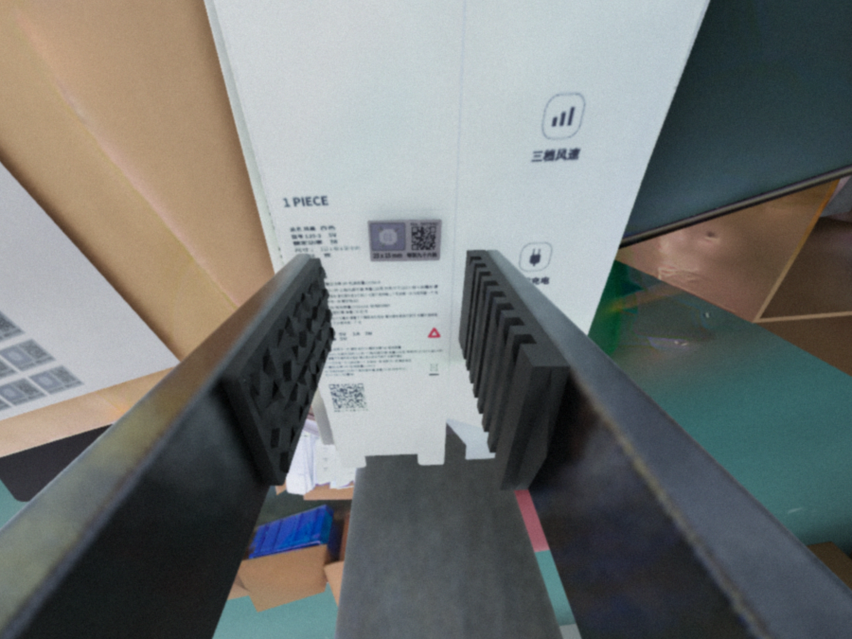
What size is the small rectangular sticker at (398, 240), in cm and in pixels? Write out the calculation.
Real size ≈ 2.5 cm
Opposite edges: (369, 241), (440, 239)
Apparent size = √((440 − 369)² + (241 − 239)²) = 71 px
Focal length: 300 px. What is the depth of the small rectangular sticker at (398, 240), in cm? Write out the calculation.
Distance = focal length × real size / apparent size = 300 × 2.5 / 71 = 10.6 cm
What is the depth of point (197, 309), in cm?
14.7
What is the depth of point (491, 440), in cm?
4.8
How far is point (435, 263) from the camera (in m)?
0.110
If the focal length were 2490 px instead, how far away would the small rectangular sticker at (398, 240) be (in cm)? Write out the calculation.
Distance = focal length × real size / apparent size = 2490 × 2.5 / 71 = 87.7 cm
